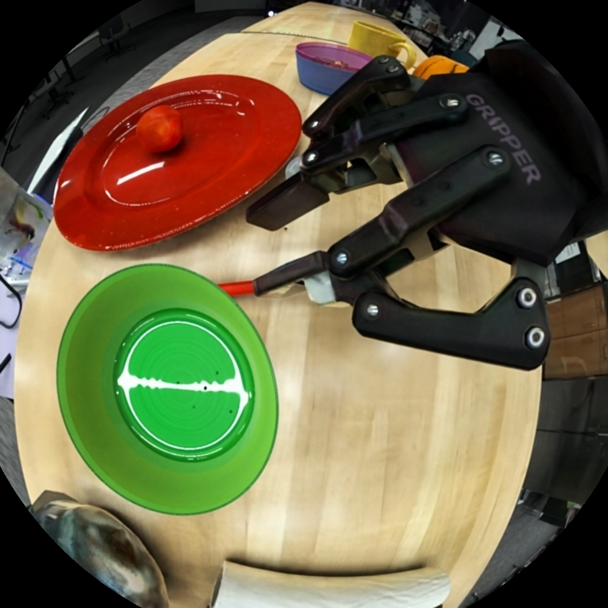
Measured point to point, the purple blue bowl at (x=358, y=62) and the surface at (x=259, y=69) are 152 millimeters apart.
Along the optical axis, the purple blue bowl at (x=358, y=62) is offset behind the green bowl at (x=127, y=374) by 100 millimeters.
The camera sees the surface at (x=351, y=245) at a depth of 70 millimeters.
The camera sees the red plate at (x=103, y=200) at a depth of 146 millimeters.
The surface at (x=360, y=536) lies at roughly 120 millimeters from the camera.
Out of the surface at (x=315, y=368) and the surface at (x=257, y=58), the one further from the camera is the surface at (x=257, y=58).
